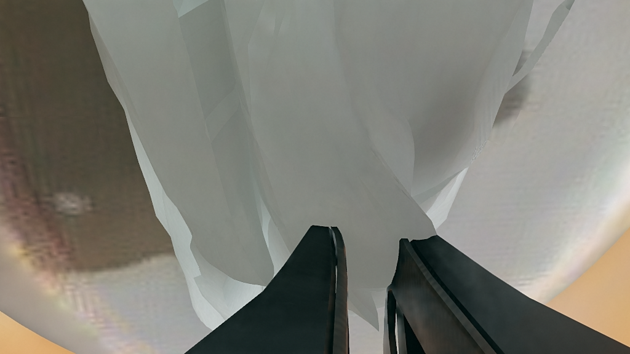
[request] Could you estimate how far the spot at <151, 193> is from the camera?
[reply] around 0.15 metres
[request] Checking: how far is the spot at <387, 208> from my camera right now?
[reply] around 0.08 metres
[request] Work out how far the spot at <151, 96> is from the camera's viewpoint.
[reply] around 0.09 metres
